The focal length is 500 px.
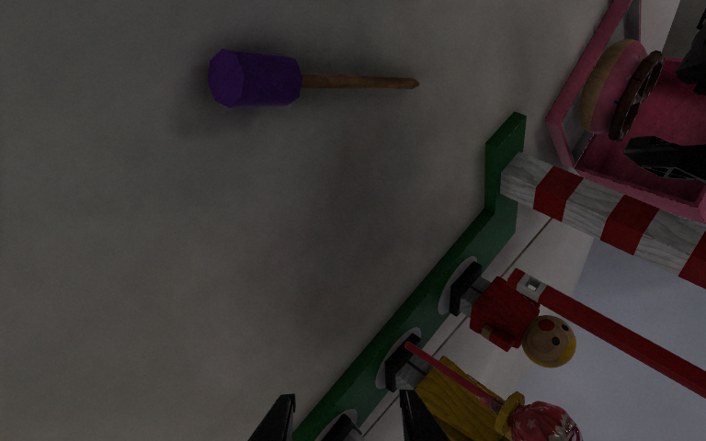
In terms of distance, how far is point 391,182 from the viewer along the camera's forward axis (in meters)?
0.219

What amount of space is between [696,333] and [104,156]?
3.117ft

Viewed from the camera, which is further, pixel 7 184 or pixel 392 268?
pixel 392 268

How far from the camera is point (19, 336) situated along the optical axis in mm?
121

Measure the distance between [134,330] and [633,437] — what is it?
0.787 meters

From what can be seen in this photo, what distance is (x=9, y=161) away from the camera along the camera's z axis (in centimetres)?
10.2

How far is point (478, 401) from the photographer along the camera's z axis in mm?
272

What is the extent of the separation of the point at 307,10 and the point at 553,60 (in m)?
0.207

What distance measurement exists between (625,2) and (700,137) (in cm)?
13.0

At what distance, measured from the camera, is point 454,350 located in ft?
1.379

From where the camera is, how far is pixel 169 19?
113mm

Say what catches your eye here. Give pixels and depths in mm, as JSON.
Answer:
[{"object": "purple tipped stick", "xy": [273, 88], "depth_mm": 126}, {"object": "red doll", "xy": [482, 298], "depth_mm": 309}, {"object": "red hanger", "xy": [557, 305], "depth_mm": 241}]

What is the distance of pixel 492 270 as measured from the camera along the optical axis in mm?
400

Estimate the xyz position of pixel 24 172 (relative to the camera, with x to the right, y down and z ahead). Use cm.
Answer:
(-6.9, -1.0, 10.5)

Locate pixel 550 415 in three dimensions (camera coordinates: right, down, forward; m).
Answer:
(0.078, 0.077, 0.196)

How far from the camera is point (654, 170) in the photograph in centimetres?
28.0

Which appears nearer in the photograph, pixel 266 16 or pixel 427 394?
pixel 266 16

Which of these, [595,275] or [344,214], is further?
[595,275]
